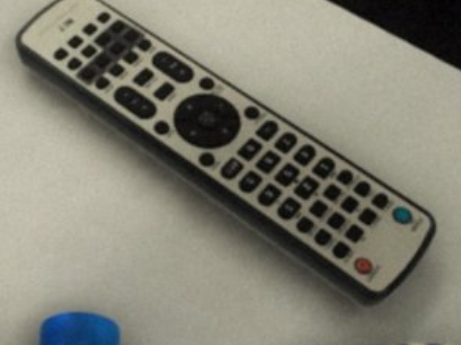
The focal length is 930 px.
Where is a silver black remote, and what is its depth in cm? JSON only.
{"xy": [375, 231], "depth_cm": 38.1}
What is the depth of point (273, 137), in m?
0.41
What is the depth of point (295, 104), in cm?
44.9
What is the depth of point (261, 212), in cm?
38.5
